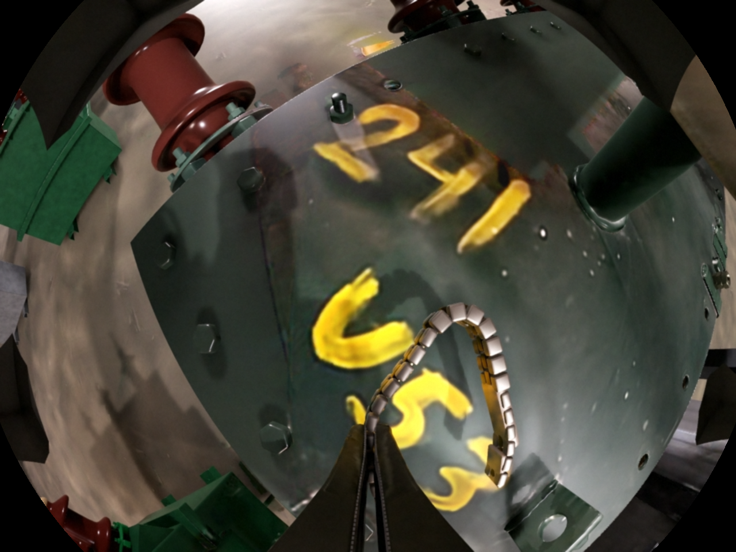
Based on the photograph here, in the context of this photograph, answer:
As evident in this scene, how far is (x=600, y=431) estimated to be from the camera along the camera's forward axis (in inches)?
4.02

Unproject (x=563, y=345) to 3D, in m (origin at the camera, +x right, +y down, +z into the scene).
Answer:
(0.105, 0.037, 0.118)

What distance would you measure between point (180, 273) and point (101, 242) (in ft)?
5.461

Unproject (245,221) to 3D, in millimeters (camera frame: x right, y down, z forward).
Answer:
(-72, -32, 147)

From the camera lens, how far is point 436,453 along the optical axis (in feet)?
0.364

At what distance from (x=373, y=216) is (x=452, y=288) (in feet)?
0.180

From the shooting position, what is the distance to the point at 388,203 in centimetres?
14.3

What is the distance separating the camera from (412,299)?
0.130 metres

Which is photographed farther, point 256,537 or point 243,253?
point 256,537

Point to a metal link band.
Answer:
(473, 317)

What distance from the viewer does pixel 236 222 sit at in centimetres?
14.7

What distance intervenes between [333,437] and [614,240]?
0.209m

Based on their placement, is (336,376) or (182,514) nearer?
(336,376)

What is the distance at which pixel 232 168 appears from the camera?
158 millimetres

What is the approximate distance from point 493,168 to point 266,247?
0.462 feet

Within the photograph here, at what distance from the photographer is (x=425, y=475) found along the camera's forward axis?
10.8cm

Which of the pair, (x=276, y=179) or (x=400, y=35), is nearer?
(x=276, y=179)

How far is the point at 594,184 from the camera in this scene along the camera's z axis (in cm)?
12.1
